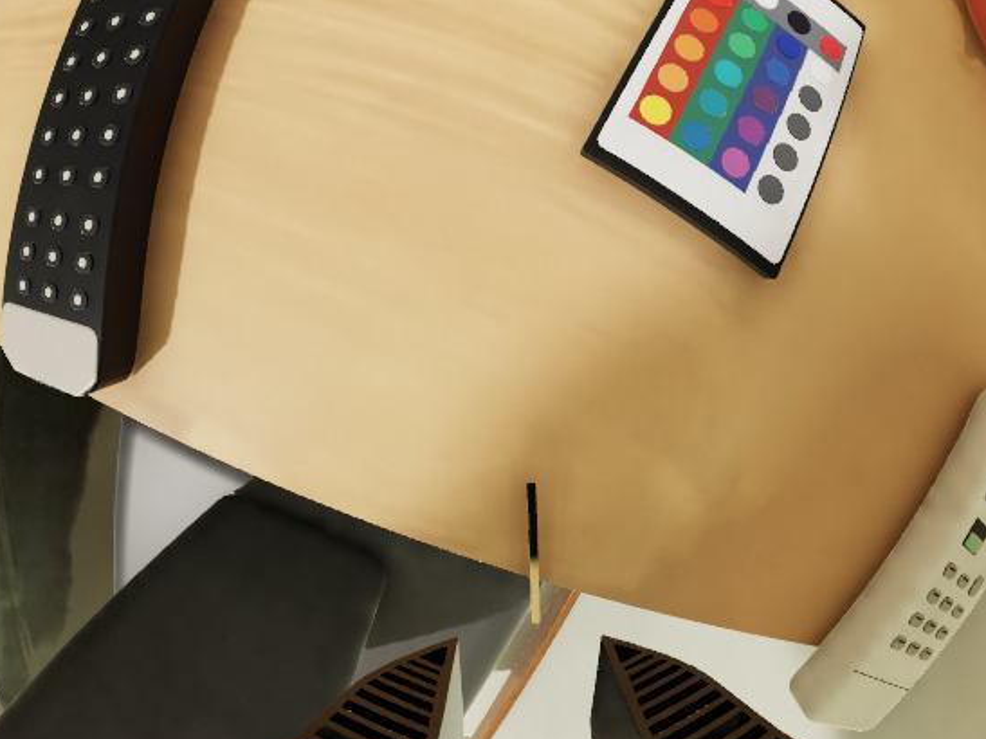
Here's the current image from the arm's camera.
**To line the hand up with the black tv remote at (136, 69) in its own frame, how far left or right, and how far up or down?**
9.5 centimetres to the left; 13.6 centimetres up

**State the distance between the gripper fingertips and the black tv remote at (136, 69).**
Around 16.8 centimetres

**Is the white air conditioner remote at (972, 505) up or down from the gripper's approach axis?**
Up

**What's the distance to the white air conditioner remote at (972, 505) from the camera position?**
Around 10.9 centimetres

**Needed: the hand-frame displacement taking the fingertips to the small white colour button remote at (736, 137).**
5.1 centimetres to the right; 11.3 centimetres up; 3.6 centimetres forward

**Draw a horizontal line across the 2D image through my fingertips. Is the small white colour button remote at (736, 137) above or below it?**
Above

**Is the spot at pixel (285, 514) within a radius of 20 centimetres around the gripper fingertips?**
Nope

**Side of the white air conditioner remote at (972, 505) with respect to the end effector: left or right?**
Right

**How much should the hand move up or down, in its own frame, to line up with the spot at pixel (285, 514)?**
10.6 centimetres down

